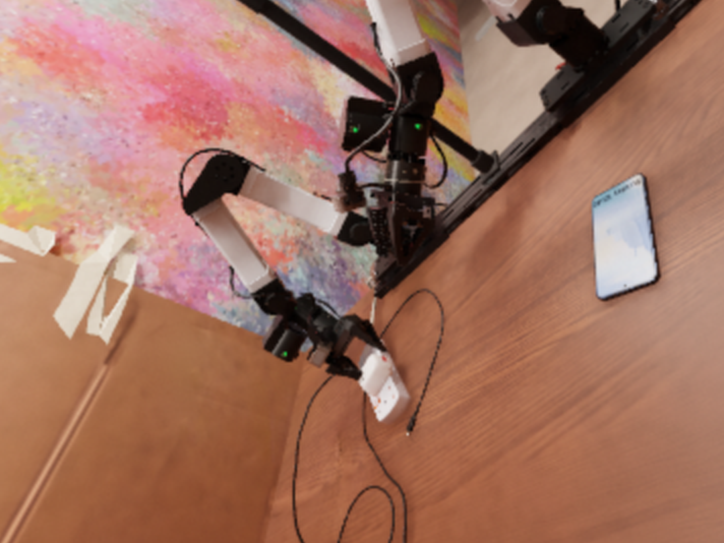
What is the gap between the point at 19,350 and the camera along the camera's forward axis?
105.9 cm

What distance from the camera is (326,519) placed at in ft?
2.926

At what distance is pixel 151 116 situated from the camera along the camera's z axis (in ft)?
5.329

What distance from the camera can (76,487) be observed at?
0.981 metres

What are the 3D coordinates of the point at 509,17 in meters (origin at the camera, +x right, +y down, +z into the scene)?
(0.205, -0.354, 0.642)

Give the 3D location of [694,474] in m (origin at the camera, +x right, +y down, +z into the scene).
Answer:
(0.274, 0.167, 0.380)

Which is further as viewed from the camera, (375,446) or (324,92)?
(324,92)

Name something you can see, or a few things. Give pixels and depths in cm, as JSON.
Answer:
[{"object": "white socket strip", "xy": [383, 407], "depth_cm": 82.8}, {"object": "phone", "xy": [633, 251], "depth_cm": 51.8}]

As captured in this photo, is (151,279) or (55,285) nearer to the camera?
(55,285)

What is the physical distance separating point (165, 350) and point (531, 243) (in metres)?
0.895

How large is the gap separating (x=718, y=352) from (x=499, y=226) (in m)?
0.436

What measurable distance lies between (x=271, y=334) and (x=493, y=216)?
481mm

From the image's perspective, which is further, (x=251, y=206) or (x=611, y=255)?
(x=251, y=206)

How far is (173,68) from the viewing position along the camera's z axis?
71.52 inches

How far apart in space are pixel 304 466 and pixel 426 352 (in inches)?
16.95

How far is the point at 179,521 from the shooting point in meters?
1.030

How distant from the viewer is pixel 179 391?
1.171m

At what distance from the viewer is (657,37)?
0.630 metres
